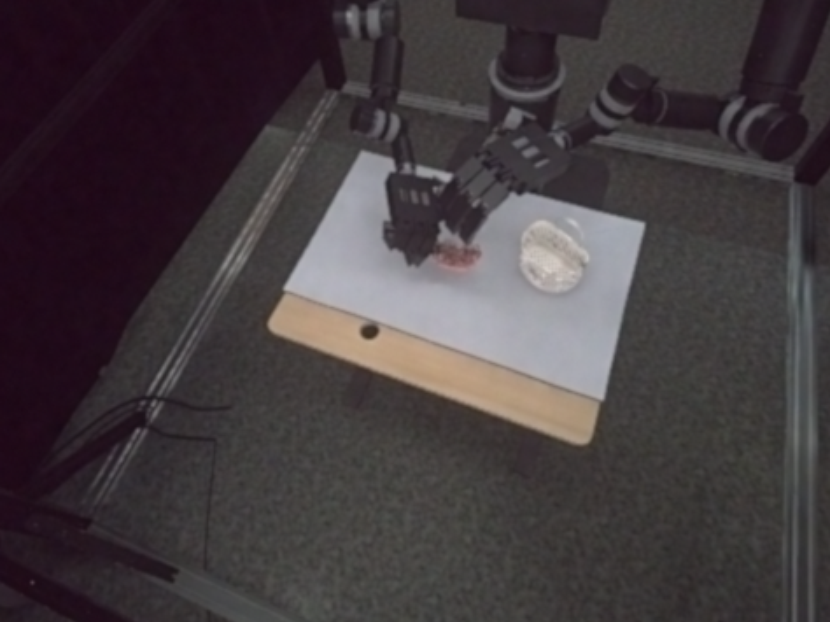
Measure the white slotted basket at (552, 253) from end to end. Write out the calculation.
Actual size: about 16.7 cm
Opposite edges: (554, 222), (554, 292)
Apparent size = 292 - 222 = 70 px
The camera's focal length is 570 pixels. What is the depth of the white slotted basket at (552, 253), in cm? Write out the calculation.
Distance = focal length * actual size / apparent size = 570 * 16.7 / 70 = 136.0 cm
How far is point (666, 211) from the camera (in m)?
2.307
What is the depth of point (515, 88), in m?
1.314
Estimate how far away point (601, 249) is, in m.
1.452
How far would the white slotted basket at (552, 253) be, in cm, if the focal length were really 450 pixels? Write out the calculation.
Distance = focal length * actual size / apparent size = 450 * 16.7 / 70 = 107.4 cm
